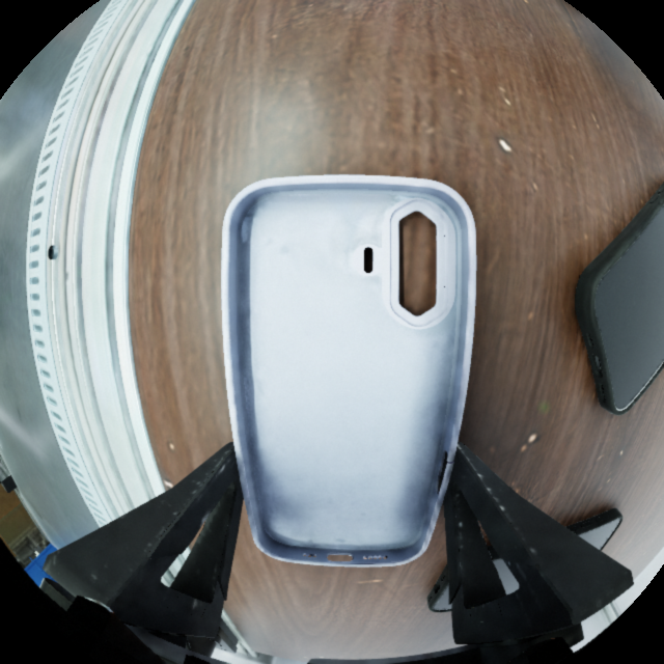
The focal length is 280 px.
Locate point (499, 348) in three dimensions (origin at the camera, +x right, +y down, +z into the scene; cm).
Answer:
(6.2, 0.6, 9.1)

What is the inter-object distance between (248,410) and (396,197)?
87 millimetres

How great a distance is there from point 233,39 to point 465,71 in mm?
105

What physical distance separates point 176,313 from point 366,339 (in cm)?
7.7

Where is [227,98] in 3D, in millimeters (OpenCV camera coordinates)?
(-43, -97, 81)

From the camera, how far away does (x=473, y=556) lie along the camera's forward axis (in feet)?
0.209

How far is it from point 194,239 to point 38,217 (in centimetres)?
15.4

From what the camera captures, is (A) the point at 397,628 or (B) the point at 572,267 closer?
(B) the point at 572,267

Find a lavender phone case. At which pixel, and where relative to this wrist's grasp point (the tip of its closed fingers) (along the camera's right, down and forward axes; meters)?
[304, 296], offset (-0.013, -0.057, -0.009)

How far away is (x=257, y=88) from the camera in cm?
8.0

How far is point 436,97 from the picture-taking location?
0.074 metres

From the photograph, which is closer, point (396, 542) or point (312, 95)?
point (312, 95)

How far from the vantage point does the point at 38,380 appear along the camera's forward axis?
0.420 feet

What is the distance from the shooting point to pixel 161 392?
0.111m

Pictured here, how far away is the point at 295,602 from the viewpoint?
0.468 ft

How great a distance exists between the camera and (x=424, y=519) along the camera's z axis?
3.78 inches

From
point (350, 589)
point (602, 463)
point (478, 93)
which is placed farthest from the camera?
point (350, 589)

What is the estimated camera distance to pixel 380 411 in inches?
3.53

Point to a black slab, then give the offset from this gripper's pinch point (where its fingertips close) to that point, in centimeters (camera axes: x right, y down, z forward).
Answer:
(597, 268), offset (9.6, -7.0, -2.4)
